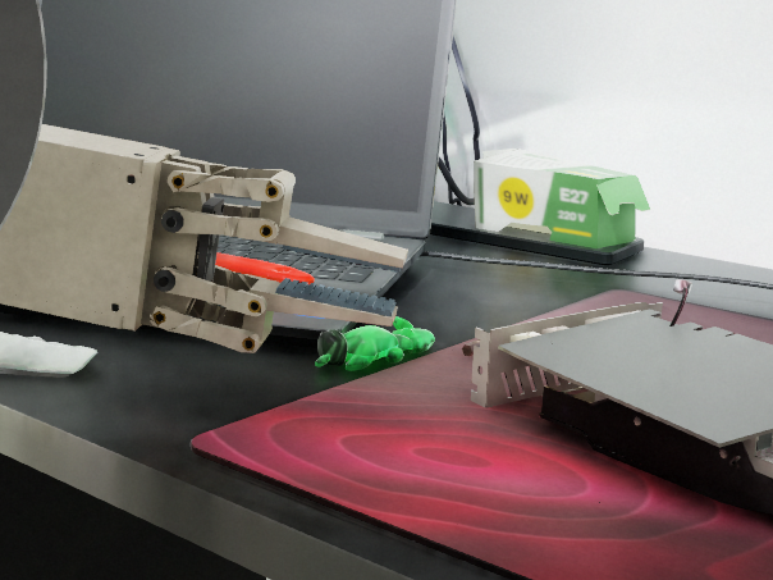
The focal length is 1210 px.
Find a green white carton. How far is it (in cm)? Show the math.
Location: (597, 199)
Endpoints: (473, 184), (636, 212)
Span in the image = sqrt((636 - 473)^2 + (212 - 184)^2) = 165 px
Real span: about 13.0 cm
Depth = focal length * real span / span in the image = 1210 * 13.0 / 165 = 95.3 cm
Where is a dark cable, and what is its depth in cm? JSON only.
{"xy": [579, 268], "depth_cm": 83.8}
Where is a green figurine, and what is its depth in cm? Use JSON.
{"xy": [347, 343], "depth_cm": 65.3}
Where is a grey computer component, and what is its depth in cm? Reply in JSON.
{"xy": [741, 397], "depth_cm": 50.3}
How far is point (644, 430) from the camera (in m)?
0.513
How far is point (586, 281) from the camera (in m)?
0.861
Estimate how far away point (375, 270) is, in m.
0.800
